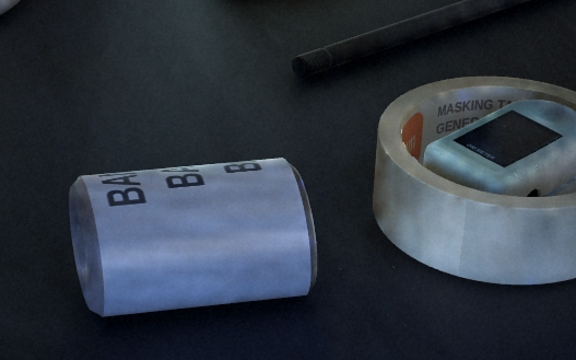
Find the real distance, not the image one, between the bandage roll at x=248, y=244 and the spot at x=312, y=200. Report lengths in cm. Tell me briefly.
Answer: Close to 8.6cm.
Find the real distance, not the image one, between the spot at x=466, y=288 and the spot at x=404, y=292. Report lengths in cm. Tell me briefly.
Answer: Close to 2.1cm.
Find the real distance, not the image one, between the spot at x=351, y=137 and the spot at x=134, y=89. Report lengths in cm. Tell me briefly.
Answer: Close to 9.0cm.
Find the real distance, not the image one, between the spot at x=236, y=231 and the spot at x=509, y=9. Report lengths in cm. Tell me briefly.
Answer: Close to 26.2cm.
